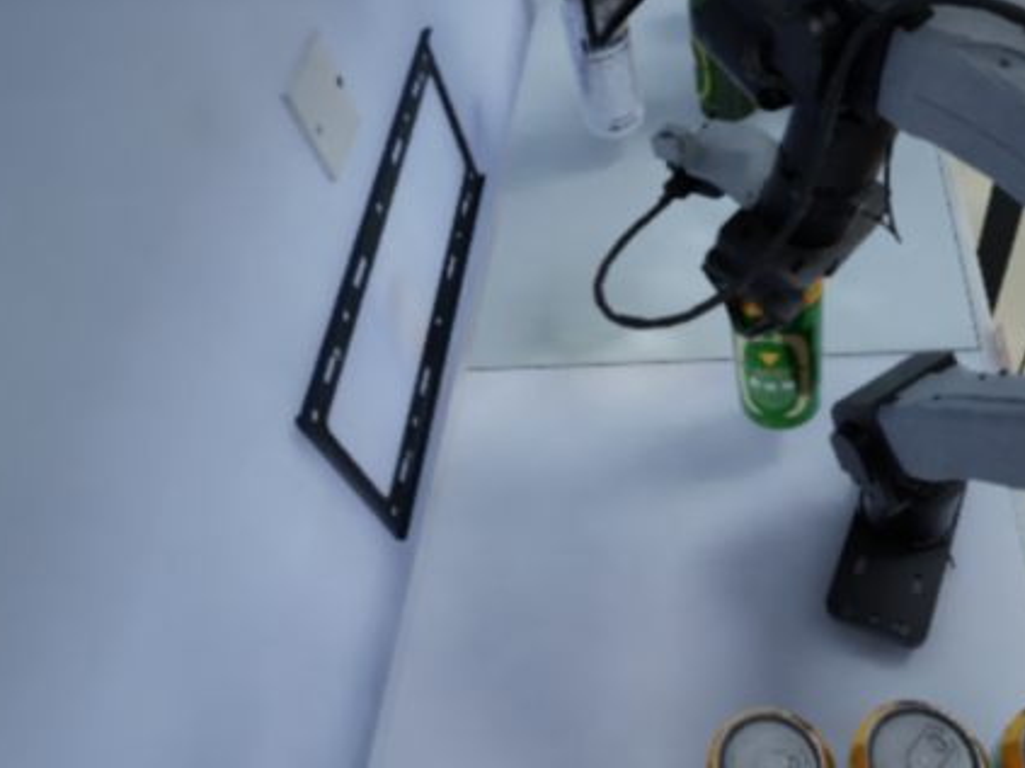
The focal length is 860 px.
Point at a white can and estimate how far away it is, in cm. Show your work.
Position in the image: (602, 81)
Endpoints: (572, 69), (634, 55)
Apparent size = √((634 - 572)² + (69 - 55)²) = 64 px
Actual size ≈ 6.6 cm
Depth = focal length × actual size / apparent size = 860 × 6.6 / 64 = 88.7 cm
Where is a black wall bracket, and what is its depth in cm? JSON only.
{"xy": [442, 311], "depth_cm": 91.1}
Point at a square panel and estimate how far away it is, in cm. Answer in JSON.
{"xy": [323, 107], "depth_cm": 66.4}
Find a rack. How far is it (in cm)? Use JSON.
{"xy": [483, 274], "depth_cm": 93.9}
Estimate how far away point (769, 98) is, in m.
0.483
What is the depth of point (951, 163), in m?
0.884
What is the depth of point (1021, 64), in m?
0.327
